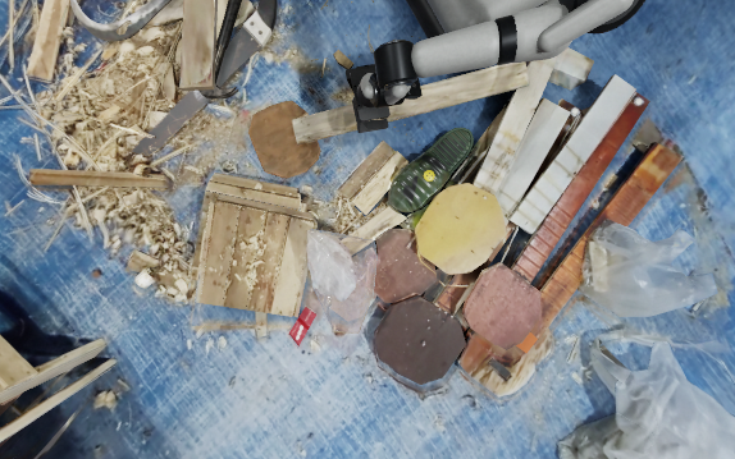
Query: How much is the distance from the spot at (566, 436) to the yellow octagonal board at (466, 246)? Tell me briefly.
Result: 59.1 centimetres
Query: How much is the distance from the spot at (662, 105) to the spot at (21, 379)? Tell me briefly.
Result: 160.3 centimetres
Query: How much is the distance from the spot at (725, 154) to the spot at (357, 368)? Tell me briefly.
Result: 112.3 centimetres
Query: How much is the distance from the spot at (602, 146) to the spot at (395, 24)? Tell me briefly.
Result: 60.2 centimetres
